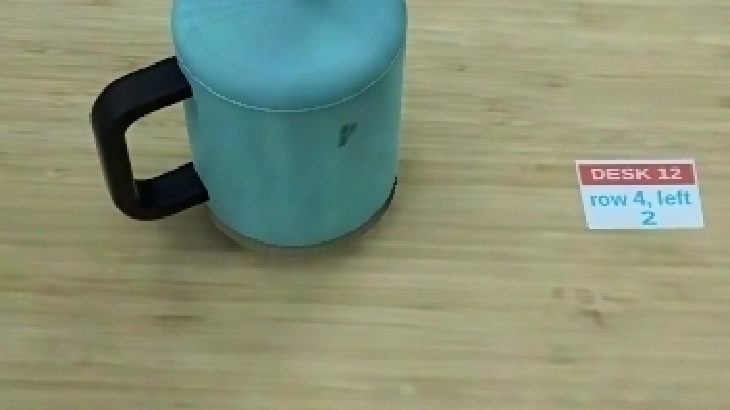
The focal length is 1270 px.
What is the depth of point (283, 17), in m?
0.474
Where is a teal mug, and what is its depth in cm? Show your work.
Position in the image: (250, 90)
Edge pixels: (118, 77), (401, 106)
Size in pixels = sqrt((401 - 118)^2 + (106 - 77)^2) = 284 px
Real size: about 10.9 cm
Distance = focal length * real size / size in pixels = 1270 * 10.9 / 284 = 48.7 cm
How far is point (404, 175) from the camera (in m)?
0.570
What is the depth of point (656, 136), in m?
0.589
